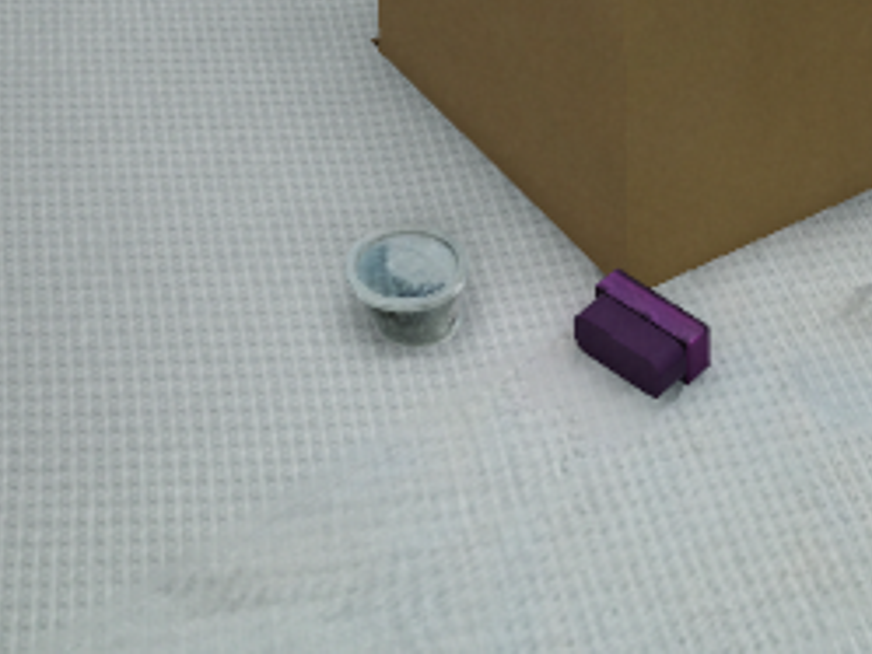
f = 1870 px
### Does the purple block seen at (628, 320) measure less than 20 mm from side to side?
nope

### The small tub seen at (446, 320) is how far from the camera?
933 mm

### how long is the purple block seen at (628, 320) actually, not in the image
64 mm

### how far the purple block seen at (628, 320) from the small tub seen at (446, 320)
92 mm

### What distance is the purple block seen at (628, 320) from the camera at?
918 mm

